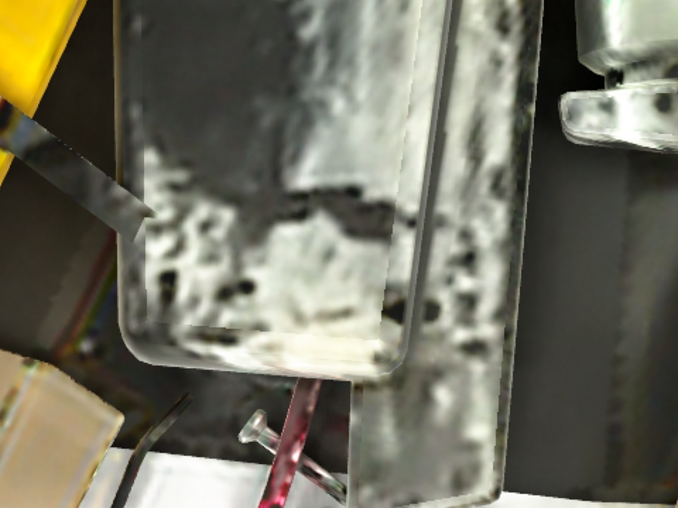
The depth at the surface at (x=243, y=304) is 60 cm.
Along the camera's viewing axis, the thin bent rod seen at (x=139, y=459) is 64 cm out.
The z-distance from the camera to the surface at (x=589, y=98) is 63 cm.
A straight line from the surface at (x=24, y=199) to the surface at (x=598, y=140) would be 10 cm long.
The distance between the lens and the surface at (x=415, y=258) is 60 cm.
